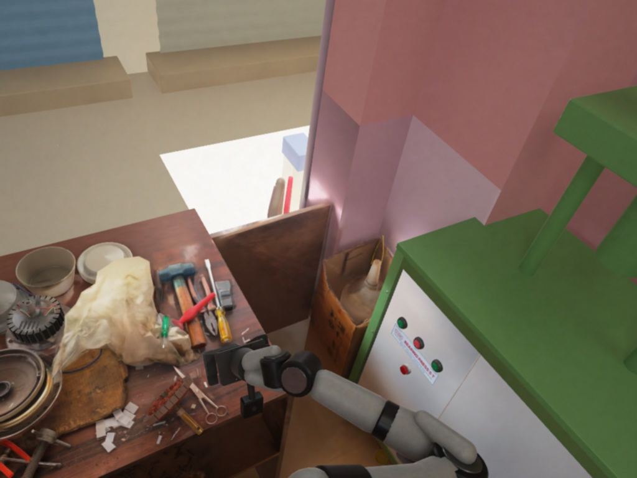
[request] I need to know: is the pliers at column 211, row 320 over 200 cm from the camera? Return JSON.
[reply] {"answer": false}
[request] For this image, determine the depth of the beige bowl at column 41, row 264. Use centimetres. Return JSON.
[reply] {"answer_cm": 137.9}
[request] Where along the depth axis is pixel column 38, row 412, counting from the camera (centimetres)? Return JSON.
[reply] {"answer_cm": 105.0}
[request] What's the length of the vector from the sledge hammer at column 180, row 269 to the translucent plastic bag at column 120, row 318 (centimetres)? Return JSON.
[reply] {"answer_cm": 25.2}
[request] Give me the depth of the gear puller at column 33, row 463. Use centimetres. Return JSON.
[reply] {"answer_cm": 101.2}
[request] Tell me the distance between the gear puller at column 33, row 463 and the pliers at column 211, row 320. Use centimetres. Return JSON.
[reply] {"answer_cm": 49.3}
